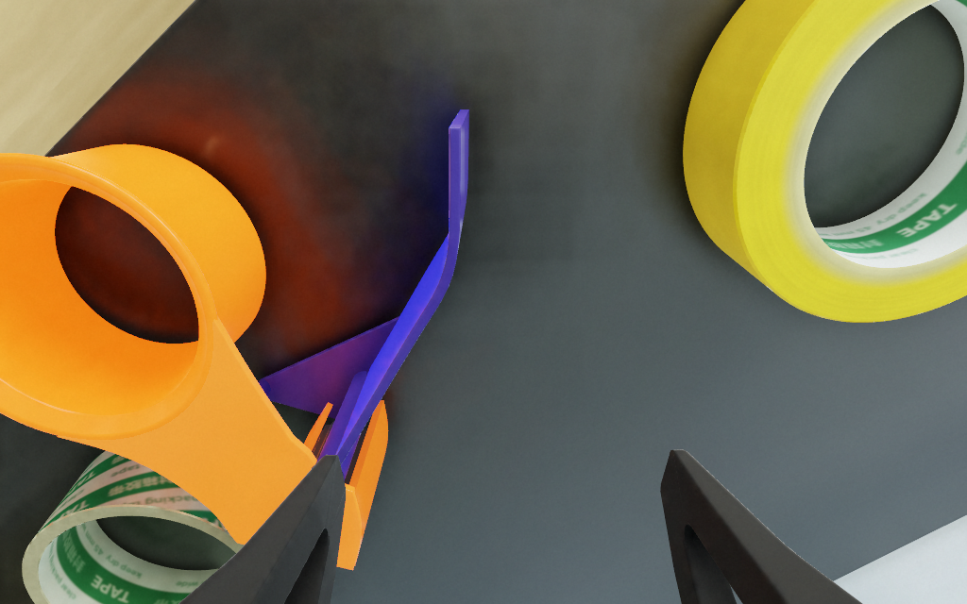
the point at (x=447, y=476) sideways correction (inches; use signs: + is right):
-0.8
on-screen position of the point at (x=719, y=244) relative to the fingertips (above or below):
above
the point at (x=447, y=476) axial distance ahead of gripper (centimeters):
8.0
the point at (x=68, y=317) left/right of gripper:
left
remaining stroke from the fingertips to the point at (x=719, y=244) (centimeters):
9.4
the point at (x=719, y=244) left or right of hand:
right
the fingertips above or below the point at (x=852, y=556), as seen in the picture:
above
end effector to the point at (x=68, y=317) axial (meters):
0.068
